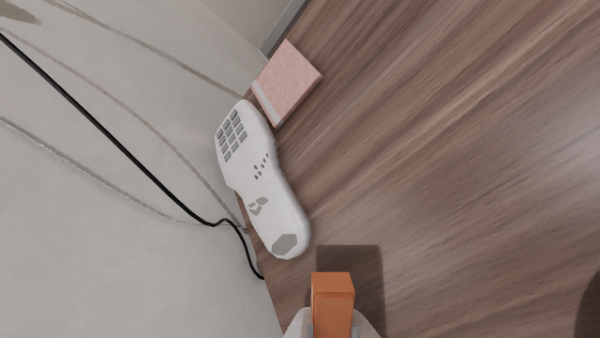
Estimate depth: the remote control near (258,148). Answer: 0.208 m
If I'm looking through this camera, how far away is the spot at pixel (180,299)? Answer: 0.152 m
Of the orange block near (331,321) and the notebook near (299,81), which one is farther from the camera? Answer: the notebook
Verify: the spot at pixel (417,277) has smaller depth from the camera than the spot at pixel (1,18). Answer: yes
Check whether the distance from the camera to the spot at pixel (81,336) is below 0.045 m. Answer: no
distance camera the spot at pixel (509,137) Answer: 0.110 m
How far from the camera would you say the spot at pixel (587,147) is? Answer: 0.094 m
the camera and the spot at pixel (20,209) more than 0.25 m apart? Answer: no
